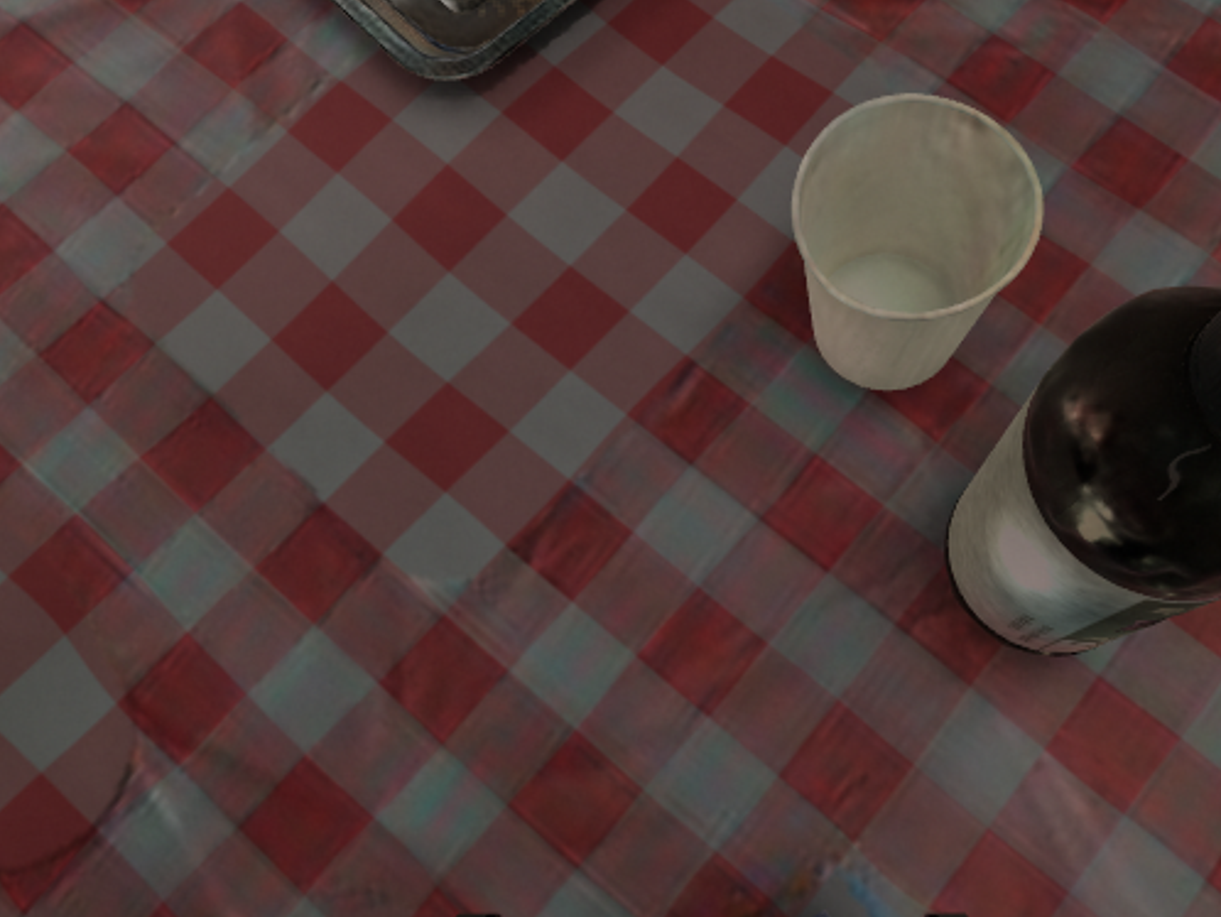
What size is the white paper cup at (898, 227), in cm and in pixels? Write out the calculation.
Actual span: about 8.6 cm
Endpoints: (814, 333), (988, 117)
Apparent span = sqrt((988 - 814)^2 + (333 - 117)^2) = 277 px
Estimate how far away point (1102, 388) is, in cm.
19.9
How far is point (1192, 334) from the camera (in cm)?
19.2
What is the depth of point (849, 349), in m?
0.329
